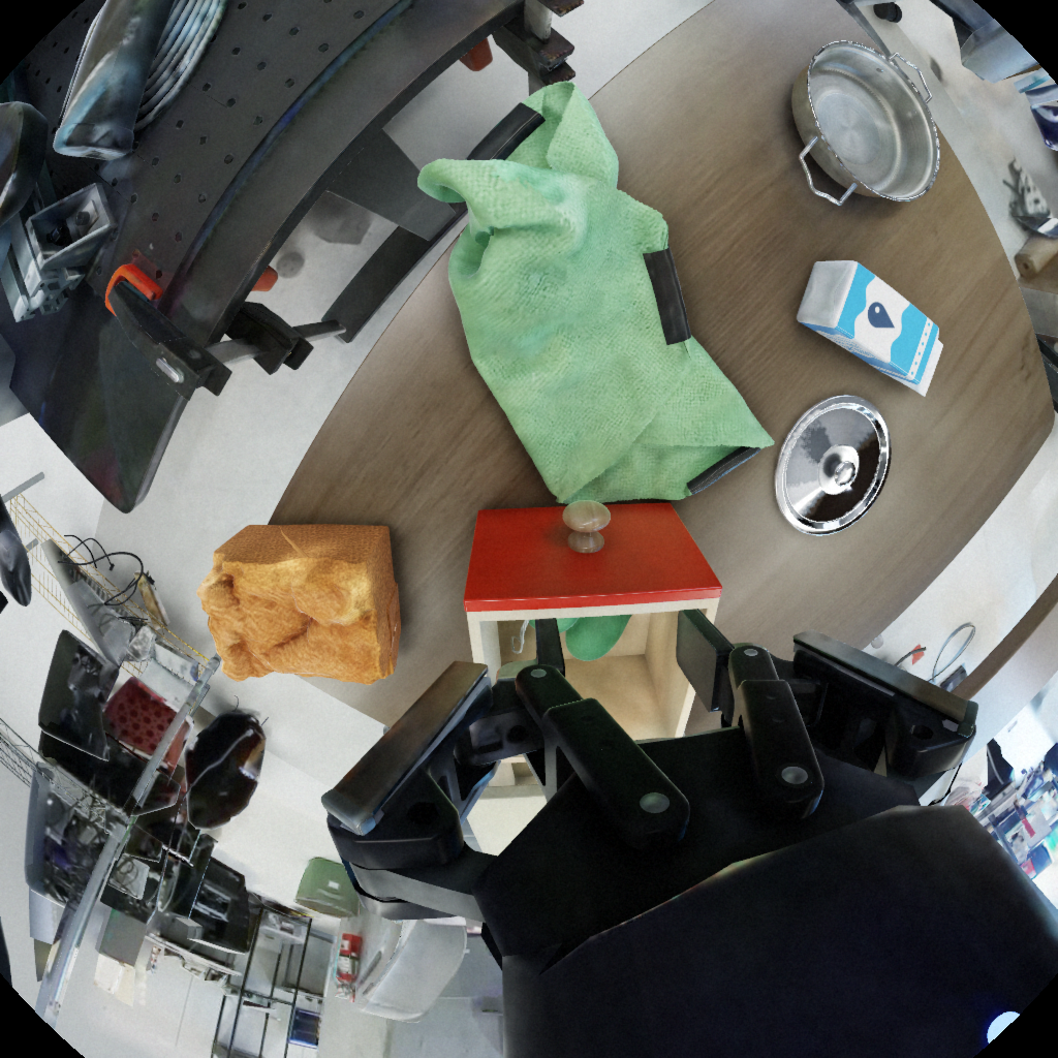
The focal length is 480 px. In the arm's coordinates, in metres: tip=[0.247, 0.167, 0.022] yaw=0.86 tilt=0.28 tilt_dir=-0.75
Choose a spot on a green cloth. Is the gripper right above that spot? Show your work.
Green cloth: pixel (605, 365)
Spot straight below the gripper: (591, 542)
Error right in the picture ≈ 0.013 m
Error up in the picture ≈ 0.078 m
Picture right, in the arm's axes = (cos(yaw), sin(yaw)) = (cos(0.86), sin(0.86)) = (0.652, 0.758)
Picture up, in the arm's axes = (-sin(yaw), cos(yaw)) = (-0.758, 0.652)
Move = error right * picture right + error up * picture up = 0.013 * (0.652, 0.758) + 0.078 * (-0.758, 0.652) = (-0.051, 0.061) m
Goal = tip + move = (0.247, 0.167) + (-0.051, 0.061) = (0.196, 0.228) m
Length of the move = sqrt((-0.051)^2 + 0.061^2) = 0.080 m
Lined up (within 0.02 m)? 0.080 >= 0.02, so no
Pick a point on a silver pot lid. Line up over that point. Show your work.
Silver pot lid: pixel (817, 493)
Spot straight below the gripper: (591, 542)
Error right in the picture ≈ 0.160 m
Error up in the picture ≈ 0.000 m
Picture right, in the arm's axes = (cos(yaw), sin(yaw)) = (cos(0.86), sin(0.86)) = (0.652, 0.758)
Picture up, in the arm's axes = (-sin(yaw), cos(yaw)) = (-0.758, 0.652)
Move = error right * picture right + error up * picture up = 0.160 * (0.652, 0.758) + 0.000 * (-0.758, 0.652) = (0.104, 0.121) m
Goal = tip + move = (0.247, 0.167) + (0.104, 0.121) = (0.351, 0.288) m
Length of the move = sqrt(0.104^2 + 0.121^2) = 0.160 m
Lined up before the move (within 0.02 m)? 0.160 >= 0.02, so no
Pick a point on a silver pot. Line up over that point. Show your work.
Silver pot: pixel (858, 135)
Spot straight below the gripper: (591, 542)
Error right in the picture ≈ 0.174 m
Error up in the picture ≈ 0.234 m
Picture right, in the arm's axes = (cos(yaw), sin(yaw)) = (cos(0.86), sin(0.86)) = (0.652, 0.758)
Picture up, in the arm's axes = (-sin(yaw), cos(yaw)) = (-0.758, 0.652)
Move = error right * picture right + error up * picture up = 0.174 * (0.652, 0.758) + 0.234 * (-0.758, 0.652) = (-0.064, 0.284) m
Goal = tip + move = (0.247, 0.167) + (-0.064, 0.284) = (0.183, 0.451) m
Length of the move = sqrt((-0.064)^2 + 0.284^2) = 0.291 m
Lined up before the move (within 0.02 m)? 0.291 >= 0.02, so no
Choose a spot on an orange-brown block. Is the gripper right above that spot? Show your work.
Orange-brown block: pixel (309, 591)
Spot straight below the gripper: (591, 542)
Error right in the picture ≈ -0.148 m
Error up in the picture ≈ -0.020 m
Picture right, in the arm's axes = (cos(yaw), sin(yaw)) = (cos(0.86), sin(0.86)) = (0.652, 0.758)
Picture up, in the arm's axes = (-sin(yaw), cos(yaw)) = (-0.758, 0.652)
Move = error right * picture right + error up * picture up = -0.148 * (0.652, 0.758) + (-0.020) * (-0.758, 0.652) = (-0.081, -0.125) m
Goal = tip + move = (0.247, 0.167) + (-0.081, -0.125) = (0.166, 0.042) m
Length of the move = sqrt((-0.081)^2 + (-0.125)^2) = 0.149 m
Lined up (within 0.02 m)? 0.149 >= 0.02, so no
